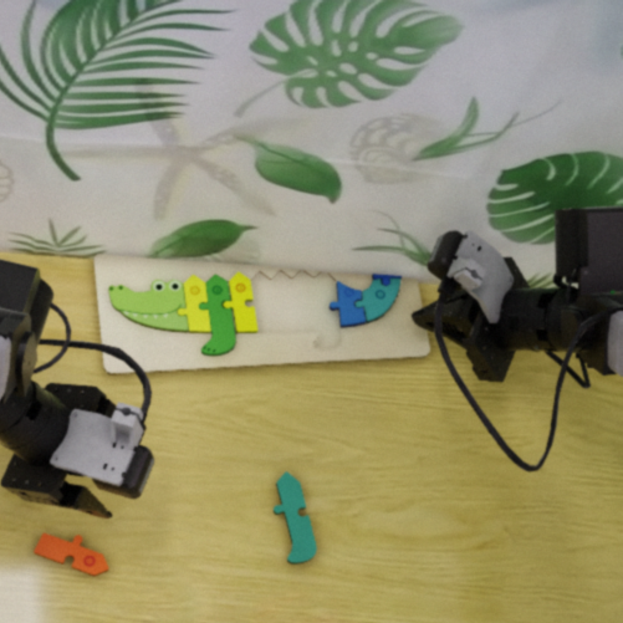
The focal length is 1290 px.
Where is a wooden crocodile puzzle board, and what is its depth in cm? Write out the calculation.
Pixel: (296, 305)
Edge pixels: (98, 312), (427, 335)
Apparent size = √((427 - 98)² + (335 - 312)²) = 330 px
True size ≈ 32.8 cm
Distance from the camera = focal length × true size / apparent size = 1290 × 32.8 / 330 = 128.2 cm
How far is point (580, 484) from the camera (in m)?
1.240
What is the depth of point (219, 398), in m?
1.248
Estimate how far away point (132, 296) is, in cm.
127.5
